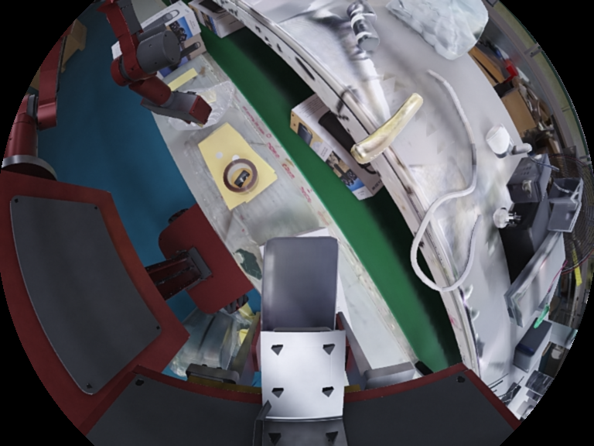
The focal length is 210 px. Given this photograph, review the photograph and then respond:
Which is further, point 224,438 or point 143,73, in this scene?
point 143,73

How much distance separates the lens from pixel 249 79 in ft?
2.212

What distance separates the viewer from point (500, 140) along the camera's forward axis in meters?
0.202

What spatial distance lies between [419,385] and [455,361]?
4.265ft

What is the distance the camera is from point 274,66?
2.233 ft

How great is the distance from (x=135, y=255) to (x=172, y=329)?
0.136 meters

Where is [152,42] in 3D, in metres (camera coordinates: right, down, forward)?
(-0.193, -0.241, 0.153)

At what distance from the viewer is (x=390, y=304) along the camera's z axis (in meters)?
0.707

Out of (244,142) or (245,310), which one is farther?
(245,310)

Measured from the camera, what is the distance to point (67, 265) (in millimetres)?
128

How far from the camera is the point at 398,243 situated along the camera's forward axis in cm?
70.8

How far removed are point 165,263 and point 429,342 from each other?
4.020 ft

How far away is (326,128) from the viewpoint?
0.564 meters

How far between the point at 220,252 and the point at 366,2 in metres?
1.088

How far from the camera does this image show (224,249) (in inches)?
39.72

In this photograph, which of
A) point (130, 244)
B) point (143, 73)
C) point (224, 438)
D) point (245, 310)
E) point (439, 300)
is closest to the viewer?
point (224, 438)

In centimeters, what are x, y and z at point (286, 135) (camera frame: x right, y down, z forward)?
(-3.7, -30.8, 68.3)

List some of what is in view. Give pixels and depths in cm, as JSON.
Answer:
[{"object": "white cord", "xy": [472, 239], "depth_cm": 22.3}, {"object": "flat box", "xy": [517, 305], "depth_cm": 14.5}, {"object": "glossy curved bar", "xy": [377, 140], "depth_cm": 19.6}]
